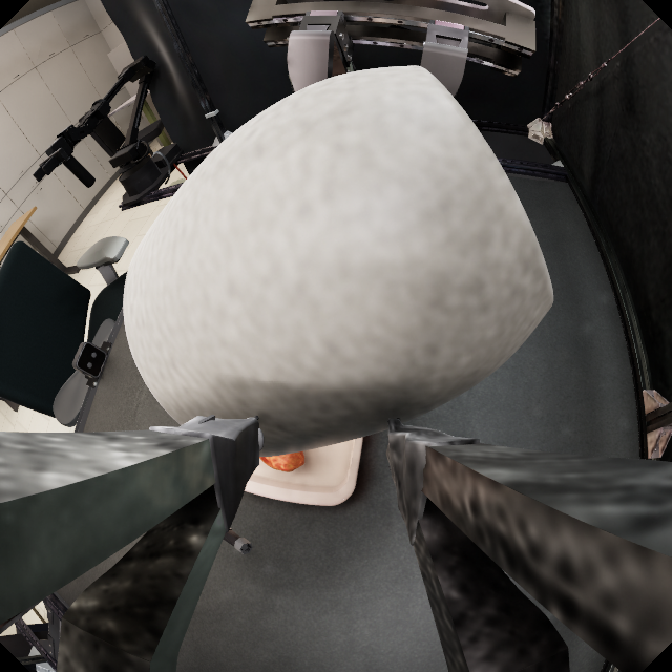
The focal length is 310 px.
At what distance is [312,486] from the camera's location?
26.8 cm

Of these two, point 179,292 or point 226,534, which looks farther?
point 226,534

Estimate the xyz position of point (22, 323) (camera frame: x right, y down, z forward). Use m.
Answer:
(-0.829, -0.032, 0.532)

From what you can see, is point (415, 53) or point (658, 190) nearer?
point (658, 190)

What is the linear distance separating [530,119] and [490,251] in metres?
0.720

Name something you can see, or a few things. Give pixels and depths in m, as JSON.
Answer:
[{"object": "deep round container", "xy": [321, 290], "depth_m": 0.053}]

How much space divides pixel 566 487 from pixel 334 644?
321 mm

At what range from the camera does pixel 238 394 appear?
0.071 m

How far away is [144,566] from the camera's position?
0.035 m

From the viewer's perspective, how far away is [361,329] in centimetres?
5.5

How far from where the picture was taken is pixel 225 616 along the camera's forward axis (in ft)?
0.706

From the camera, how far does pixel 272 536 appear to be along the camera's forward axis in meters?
0.255

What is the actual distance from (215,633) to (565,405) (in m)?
0.435

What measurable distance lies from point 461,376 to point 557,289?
0.353 m

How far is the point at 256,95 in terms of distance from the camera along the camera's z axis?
54.6 centimetres

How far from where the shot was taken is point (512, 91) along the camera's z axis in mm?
420

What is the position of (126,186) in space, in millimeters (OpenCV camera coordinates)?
(-525, -375, 600)

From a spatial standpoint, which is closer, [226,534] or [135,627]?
[135,627]
